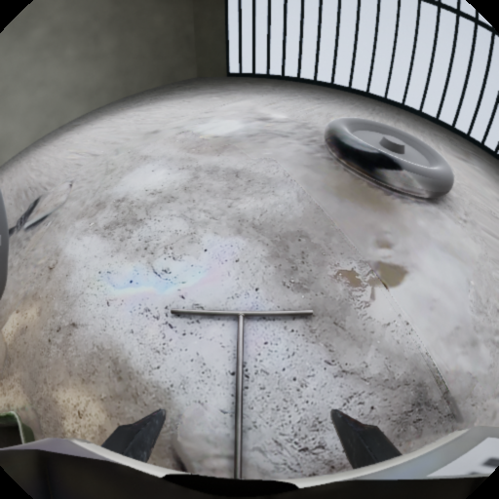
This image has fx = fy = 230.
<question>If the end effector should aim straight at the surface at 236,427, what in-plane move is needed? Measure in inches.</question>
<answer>0.5 inches left, then 3.6 inches down</answer>
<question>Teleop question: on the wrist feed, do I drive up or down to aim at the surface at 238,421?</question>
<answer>down</answer>
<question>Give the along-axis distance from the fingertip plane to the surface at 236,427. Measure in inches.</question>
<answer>3.6 inches</answer>
